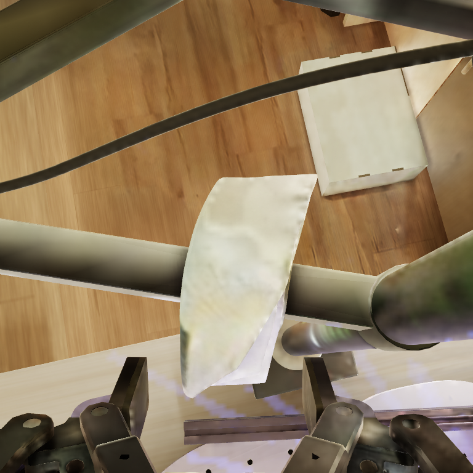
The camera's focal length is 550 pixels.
Prompt: how should the end effector move to reach the surface at column 22, row 26, relative to itself
(a) 7 centimetres to the left, 13 centimetres up and 2 centimetres forward (b) 7 centimetres to the left, 13 centimetres down and 2 centimetres forward (c) 7 centimetres to the right, 13 centimetres up and 2 centimetres forward (d) 7 centimetres to the right, 13 centimetres down and 2 centimetres forward
Response: (a)

Prompt: Say whether I should move up or down, in my camera's view, to point at the surface at column 186, row 429.
(a) down (b) up
Response: (a)

Prompt: fingertips to the surface at column 186, row 429, forward component along the gripper's pointing direction only?
(a) 11 centimetres (b) 3 centimetres (c) 24 centimetres (d) 5 centimetres
Response: (c)

Prompt: Is the robot's tool lined up with the surface at column 266, row 373, allowing 2.7 centimetres of error?
(a) No (b) Yes
Response: (b)

Prompt: How far is the surface at column 186, row 429 displaced sideways from the gripper fingers?
(a) 4 centimetres to the right (b) 4 centimetres to the left
Response: (b)

